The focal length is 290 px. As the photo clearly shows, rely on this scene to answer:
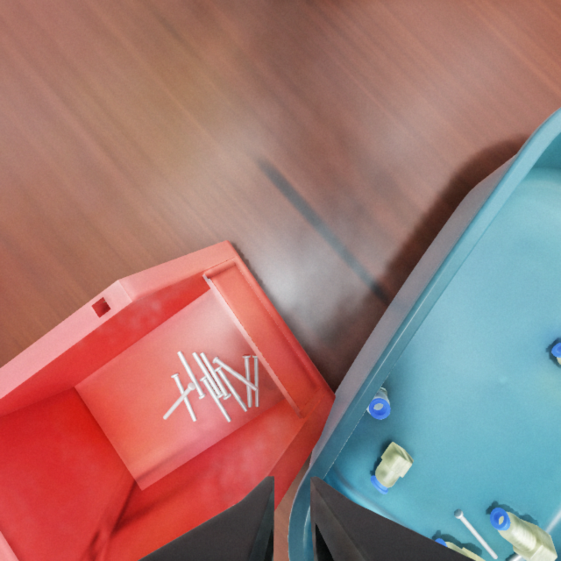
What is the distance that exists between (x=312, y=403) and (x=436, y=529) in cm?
11.1

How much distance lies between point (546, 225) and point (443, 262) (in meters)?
0.10

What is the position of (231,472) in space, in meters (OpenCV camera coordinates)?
(-0.023, 0.091, 0.138)

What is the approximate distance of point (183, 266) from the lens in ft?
0.46

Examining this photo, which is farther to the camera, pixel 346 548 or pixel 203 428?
pixel 203 428

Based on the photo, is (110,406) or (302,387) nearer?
(302,387)

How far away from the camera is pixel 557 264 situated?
0.521 ft

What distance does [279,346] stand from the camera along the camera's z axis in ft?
0.51

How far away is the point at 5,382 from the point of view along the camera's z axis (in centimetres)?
12.4

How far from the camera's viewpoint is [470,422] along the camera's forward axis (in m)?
0.17

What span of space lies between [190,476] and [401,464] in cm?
11.5

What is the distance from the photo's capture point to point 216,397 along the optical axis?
0.18 m

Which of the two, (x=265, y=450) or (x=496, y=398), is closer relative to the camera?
(x=265, y=450)

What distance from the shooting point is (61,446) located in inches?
6.52

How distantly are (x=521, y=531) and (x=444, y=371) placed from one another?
86mm

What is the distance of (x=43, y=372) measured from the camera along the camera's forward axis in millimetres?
130

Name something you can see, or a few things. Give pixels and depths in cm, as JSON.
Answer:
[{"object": "cream connector", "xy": [524, 543], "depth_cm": 15.1}]

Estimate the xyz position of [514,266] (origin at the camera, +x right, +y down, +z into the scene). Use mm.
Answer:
(128, -8, 161)
